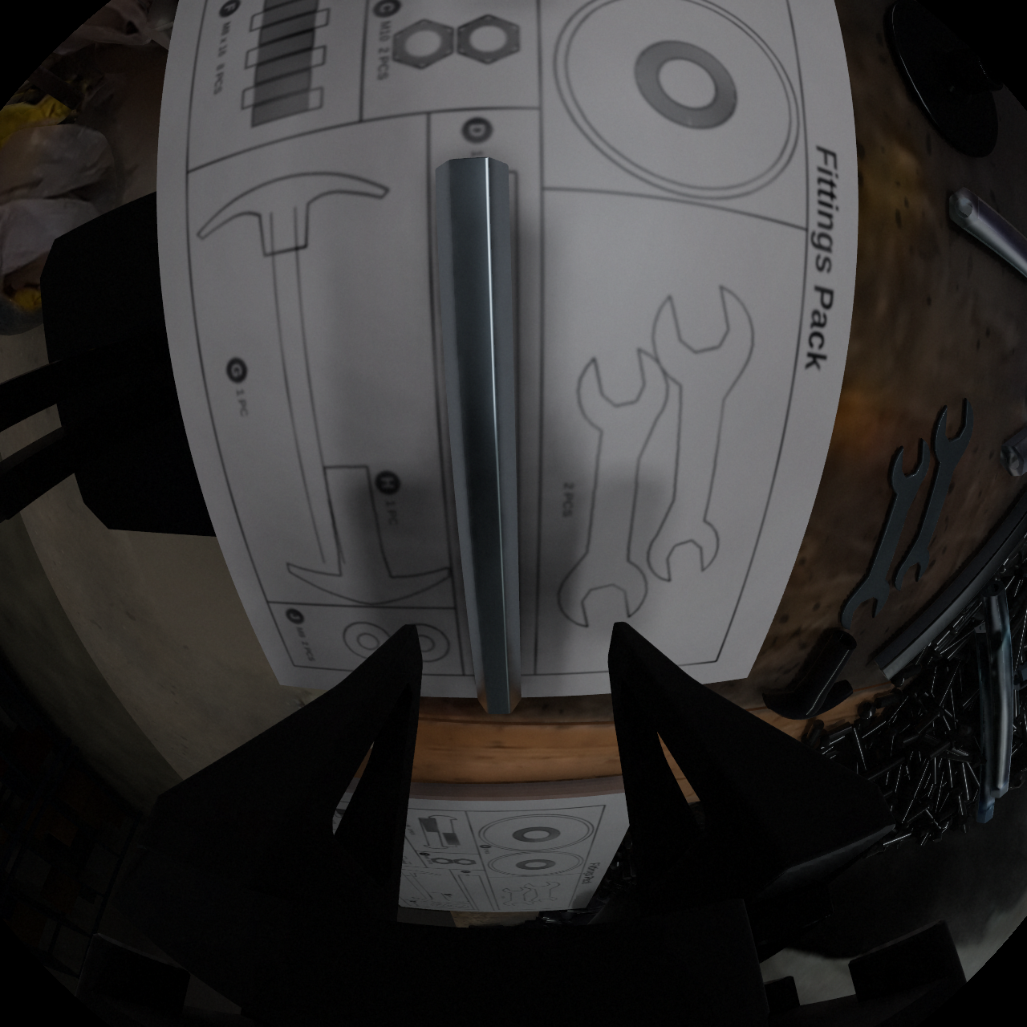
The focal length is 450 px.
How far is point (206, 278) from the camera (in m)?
0.103
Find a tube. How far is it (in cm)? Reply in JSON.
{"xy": [462, 291], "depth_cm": 9.7}
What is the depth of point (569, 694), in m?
0.188
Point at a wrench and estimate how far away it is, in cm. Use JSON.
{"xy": [876, 578], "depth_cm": 16.3}
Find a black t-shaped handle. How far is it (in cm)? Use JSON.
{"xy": [813, 701], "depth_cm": 18.3}
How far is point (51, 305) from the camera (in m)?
0.449
